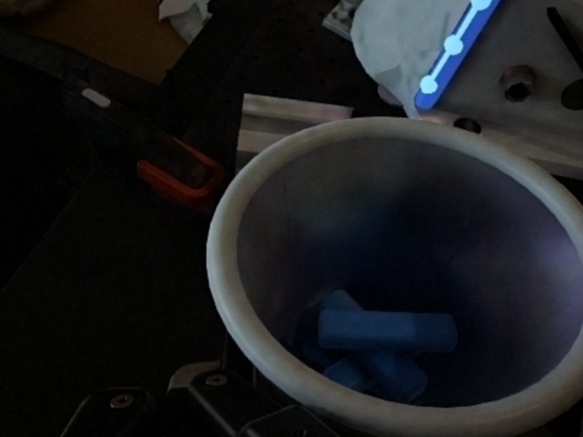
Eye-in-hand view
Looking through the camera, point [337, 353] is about 7.1 in away.
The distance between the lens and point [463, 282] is 6.7 in.
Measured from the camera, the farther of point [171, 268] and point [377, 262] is point [171, 268].
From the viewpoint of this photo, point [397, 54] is 11.9 in away.
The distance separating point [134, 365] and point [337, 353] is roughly 5.1 in.
